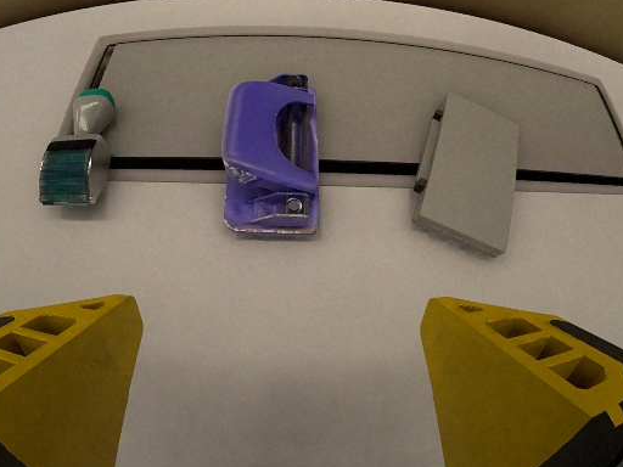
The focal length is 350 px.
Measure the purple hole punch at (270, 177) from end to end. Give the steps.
Physical size ~ 8.4 cm
Opposite edges: (270, 79), (270, 235)
Size in the image = 235 - 79 = 156 px
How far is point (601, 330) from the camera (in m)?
0.15
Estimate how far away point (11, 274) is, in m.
0.17
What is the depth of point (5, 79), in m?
0.24
